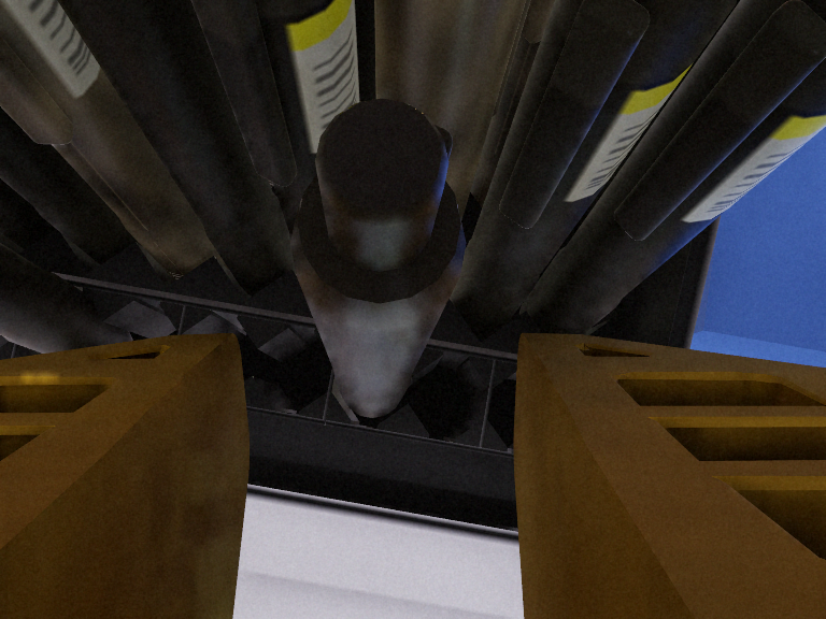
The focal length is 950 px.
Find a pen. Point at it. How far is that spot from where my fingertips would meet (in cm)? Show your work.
Where the fingertips would meet: at (380, 378), depth ≈ 8.7 cm
Pen: at (379, 213), depth ≈ 4.1 cm
Ahead = object depth - fingertip depth = 4.1 - 8.7 = -4.6 cm
Right of the fingertips ≈ 0.1 cm
Down from the fingertips ≈ -1.1 cm
Straight-line distance = √(ahead² + right² + down²) = √((-4.6)² + 0.1² + (-1.1)²) = 4.7 cm
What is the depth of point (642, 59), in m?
0.061
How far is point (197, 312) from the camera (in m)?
0.149
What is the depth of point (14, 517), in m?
0.036
